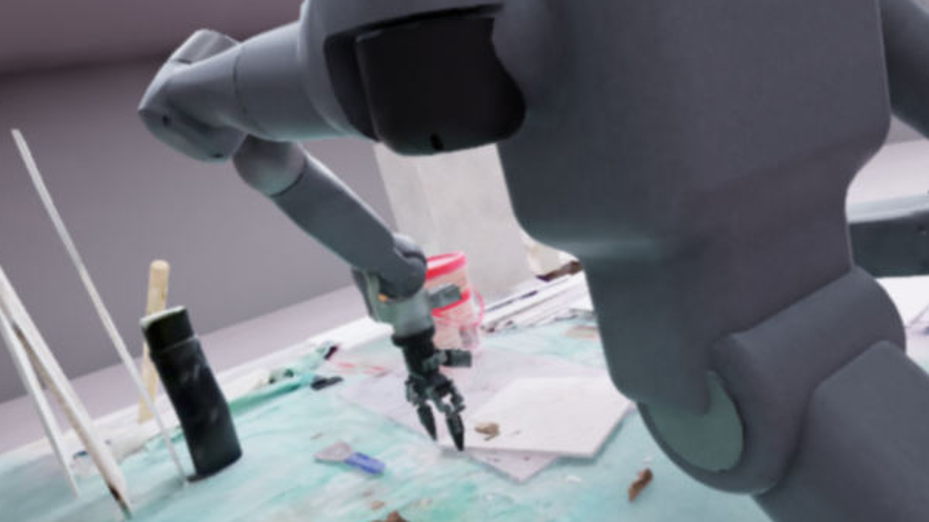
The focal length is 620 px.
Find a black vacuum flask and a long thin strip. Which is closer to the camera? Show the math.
Black vacuum flask: at (205, 421), depth ~ 122.1 cm
Long thin strip: at (22, 145), depth ~ 103.5 cm
Compare the depths: 103.5 < 122.1
Closer to the camera: long thin strip
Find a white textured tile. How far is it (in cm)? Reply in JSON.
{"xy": [541, 402], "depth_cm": 112.6}
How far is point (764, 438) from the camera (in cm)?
43.5
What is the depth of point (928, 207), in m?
0.629
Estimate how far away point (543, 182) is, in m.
0.454
